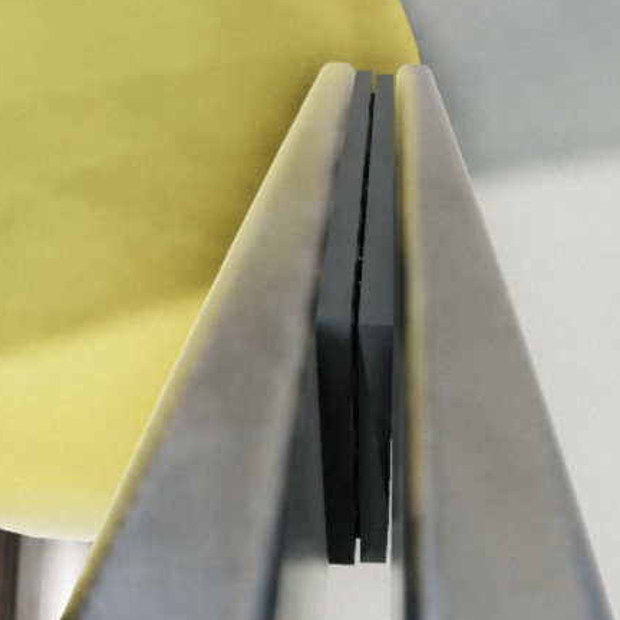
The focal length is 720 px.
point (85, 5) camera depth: 3.1 inches.
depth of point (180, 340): 3.4 inches.
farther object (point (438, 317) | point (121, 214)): Point (121, 214).
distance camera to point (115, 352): 3.3 inches.
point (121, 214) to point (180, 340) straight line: 0.7 inches.
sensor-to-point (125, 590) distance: 1.0 inches.
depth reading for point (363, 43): 3.6 inches.
